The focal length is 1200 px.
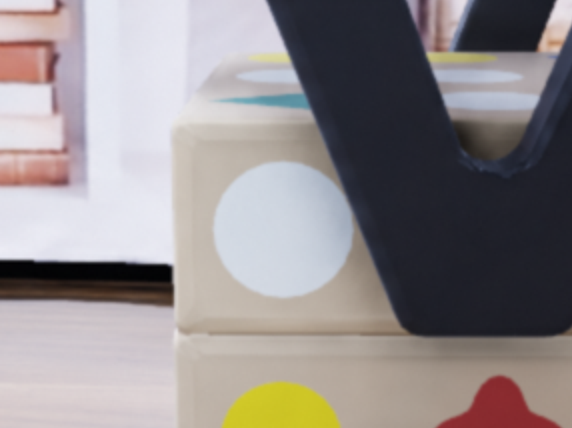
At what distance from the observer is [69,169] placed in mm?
655

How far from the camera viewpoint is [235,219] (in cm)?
10.1

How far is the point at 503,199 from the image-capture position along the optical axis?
0.311 ft

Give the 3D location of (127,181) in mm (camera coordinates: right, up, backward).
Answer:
(-86, 18, -649)

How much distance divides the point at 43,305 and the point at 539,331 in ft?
1.959

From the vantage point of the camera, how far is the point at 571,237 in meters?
0.096

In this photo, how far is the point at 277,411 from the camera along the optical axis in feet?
0.345

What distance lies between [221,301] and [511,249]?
0.082 feet

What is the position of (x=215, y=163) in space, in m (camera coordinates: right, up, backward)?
(-0.006, 0.004, -0.100)

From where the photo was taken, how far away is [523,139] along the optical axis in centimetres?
9.8

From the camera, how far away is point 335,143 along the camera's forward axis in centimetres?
9.3

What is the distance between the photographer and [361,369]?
0.341 ft

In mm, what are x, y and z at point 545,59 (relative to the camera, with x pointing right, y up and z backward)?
(31, 19, -143)

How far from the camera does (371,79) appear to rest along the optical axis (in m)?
0.091

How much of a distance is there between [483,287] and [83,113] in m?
0.568

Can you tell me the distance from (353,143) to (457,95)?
2.2cm
